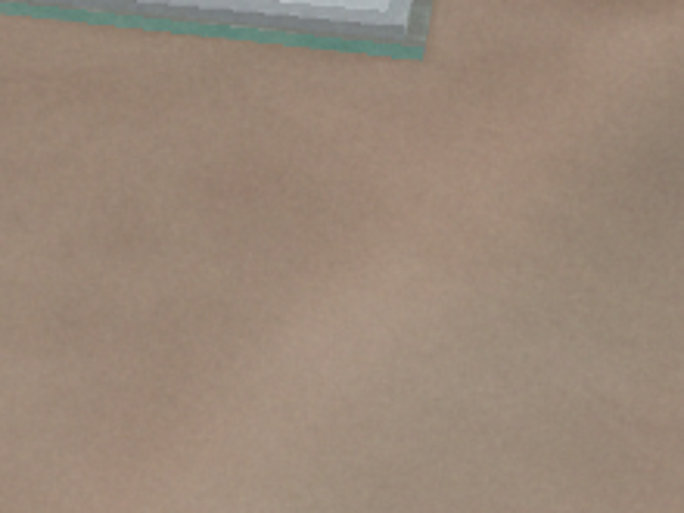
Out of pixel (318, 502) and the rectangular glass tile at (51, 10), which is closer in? pixel (318, 502)
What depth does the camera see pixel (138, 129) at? around 19.9 cm
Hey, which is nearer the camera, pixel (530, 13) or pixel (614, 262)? pixel (614, 262)
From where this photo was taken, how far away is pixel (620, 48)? around 21.9 cm
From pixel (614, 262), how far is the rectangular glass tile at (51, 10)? around 11.2 cm
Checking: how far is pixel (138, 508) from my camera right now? around 15.0 cm
